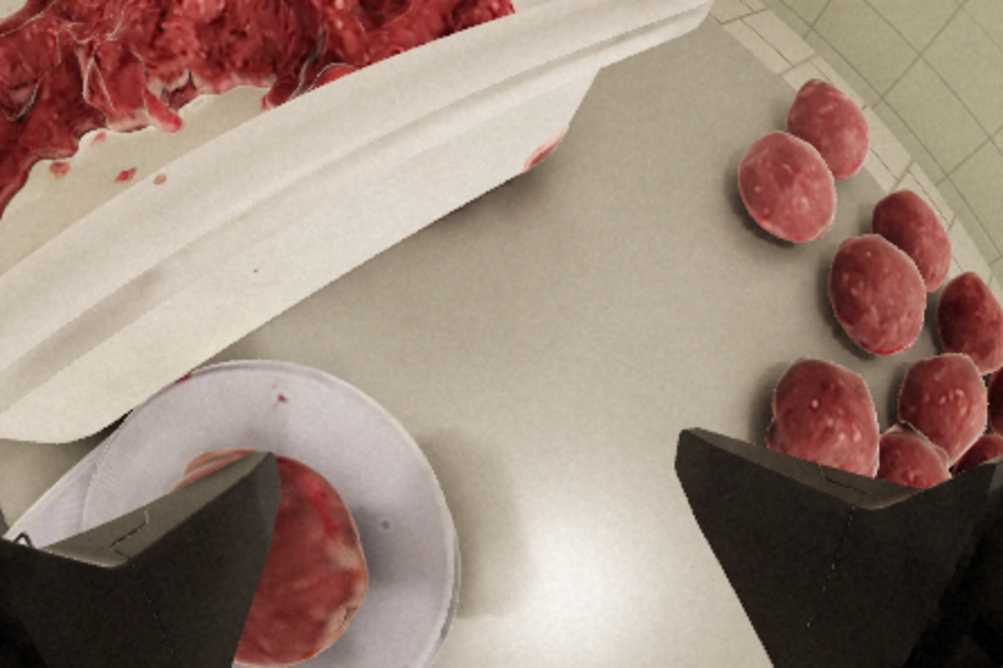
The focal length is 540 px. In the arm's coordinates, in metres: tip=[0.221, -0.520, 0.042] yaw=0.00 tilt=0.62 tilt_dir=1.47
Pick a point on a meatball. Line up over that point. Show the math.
Meatball: at (884, 277)
Spot straight below the gripper: (441, 496)
Gap right in the picture ≈ 0.248 m
Gap up in the picture ≈ 0.084 m
Picture right, in the arm's axes = (cos(yaw), sin(yaw)) = (cos(0.00), sin(0.00)) = (1.000, 0.000)
Picture up, in the arm's axes = (-sin(yaw), cos(yaw)) = (0.000, 1.000)
Move = gap right · picture right + gap up · picture up = 0.248 · (1.000, 0.000) + 0.084 · (0.000, 1.000) = (0.248, 0.084) m
New position = tip + move = (0.221, -0.520) + (0.248, 0.084) = (0.469, -0.436) m
Length of the move = √(0.248² + 0.084²) = 0.262 m
Already lined up (within 0.02 m)? 0.262 ≥ 0.02, so no
